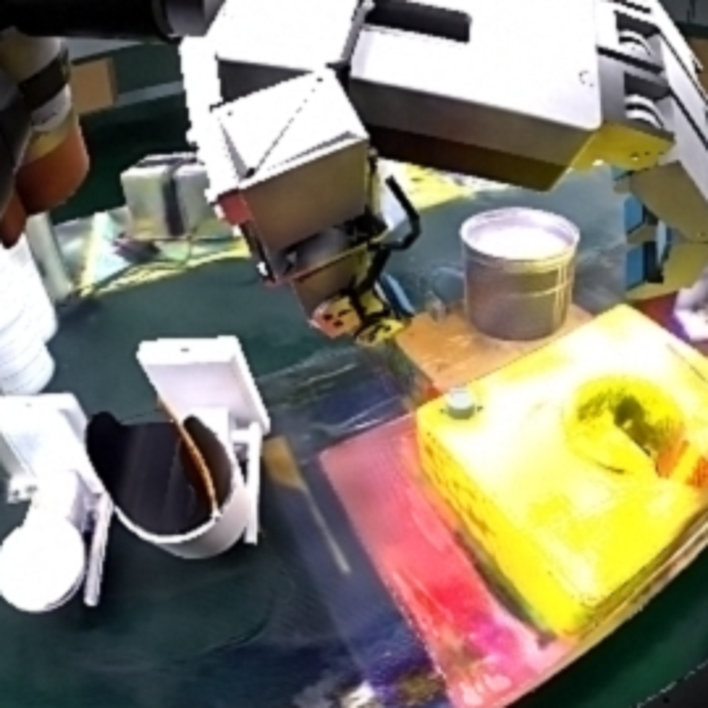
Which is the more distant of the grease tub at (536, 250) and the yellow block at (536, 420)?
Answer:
the grease tub
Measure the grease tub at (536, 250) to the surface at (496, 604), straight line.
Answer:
38 cm
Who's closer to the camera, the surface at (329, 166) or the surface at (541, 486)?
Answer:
the surface at (329, 166)
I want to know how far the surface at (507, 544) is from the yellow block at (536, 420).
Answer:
11 cm
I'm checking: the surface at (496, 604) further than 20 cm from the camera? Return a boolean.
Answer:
true
